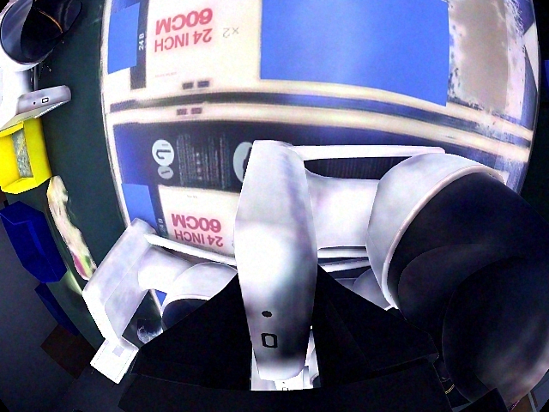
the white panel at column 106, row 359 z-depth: 17.4 in.
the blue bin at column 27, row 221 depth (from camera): 11.8 in.
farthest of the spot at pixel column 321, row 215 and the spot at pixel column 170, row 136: The spot at pixel column 170, row 136.
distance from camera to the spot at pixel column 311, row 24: 6.1 in.
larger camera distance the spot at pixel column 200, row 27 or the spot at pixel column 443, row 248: The spot at pixel column 200, row 27.
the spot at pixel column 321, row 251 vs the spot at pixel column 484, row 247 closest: The spot at pixel column 484, row 247.
